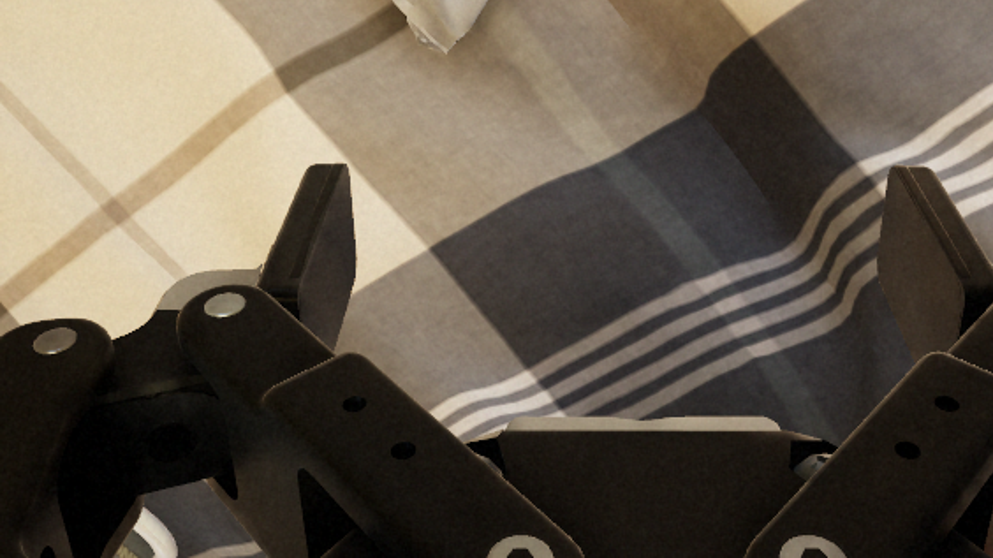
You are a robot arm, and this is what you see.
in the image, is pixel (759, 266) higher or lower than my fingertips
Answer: Lower.
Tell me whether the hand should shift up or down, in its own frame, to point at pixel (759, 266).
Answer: Down.
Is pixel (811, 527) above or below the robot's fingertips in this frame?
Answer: Below.
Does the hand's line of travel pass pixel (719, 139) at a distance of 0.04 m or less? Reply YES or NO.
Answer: NO.
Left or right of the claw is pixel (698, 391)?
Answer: Right.
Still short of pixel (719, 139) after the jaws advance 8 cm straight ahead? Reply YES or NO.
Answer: YES.
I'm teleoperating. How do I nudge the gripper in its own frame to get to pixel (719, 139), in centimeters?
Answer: Right 4.1 cm, down 6.8 cm, forward 15.1 cm.
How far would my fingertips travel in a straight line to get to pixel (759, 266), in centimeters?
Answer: 20.5 cm.
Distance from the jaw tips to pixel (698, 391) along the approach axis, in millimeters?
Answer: 161 mm.
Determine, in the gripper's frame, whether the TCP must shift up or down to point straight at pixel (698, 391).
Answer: Down.
